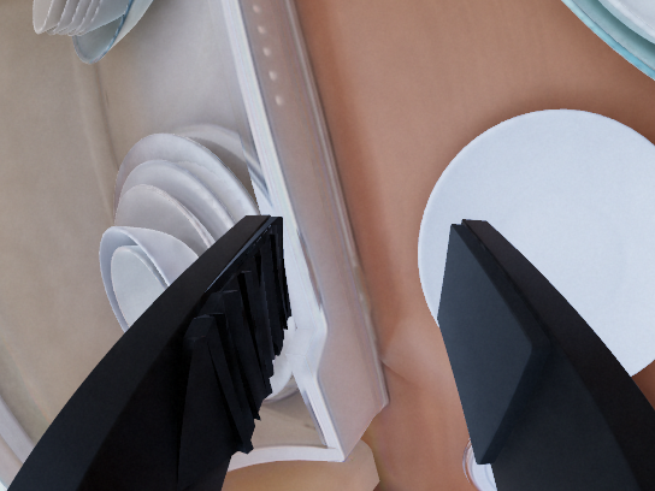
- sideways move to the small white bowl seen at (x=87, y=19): 21.4 cm left
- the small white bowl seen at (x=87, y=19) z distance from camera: 13.8 cm
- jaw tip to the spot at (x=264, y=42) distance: 16.7 cm
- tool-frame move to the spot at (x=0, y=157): 35.2 cm left; 6.3 cm up; 13.5 cm forward
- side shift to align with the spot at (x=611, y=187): 12.1 cm right
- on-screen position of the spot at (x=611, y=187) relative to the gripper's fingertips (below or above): above
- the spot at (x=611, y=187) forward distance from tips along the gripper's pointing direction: 6.4 cm
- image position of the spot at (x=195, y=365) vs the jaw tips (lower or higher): lower
